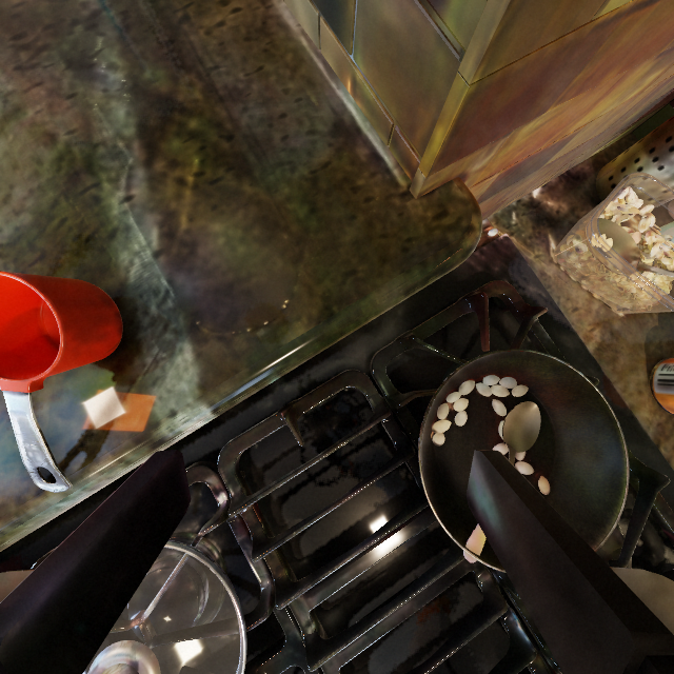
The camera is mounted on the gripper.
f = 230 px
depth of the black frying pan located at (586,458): 240 millimetres
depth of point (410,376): 317 millimetres
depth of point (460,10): 93 millimetres
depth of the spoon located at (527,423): 252 millimetres
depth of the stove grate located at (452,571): 264 millimetres
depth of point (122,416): 141 millimetres
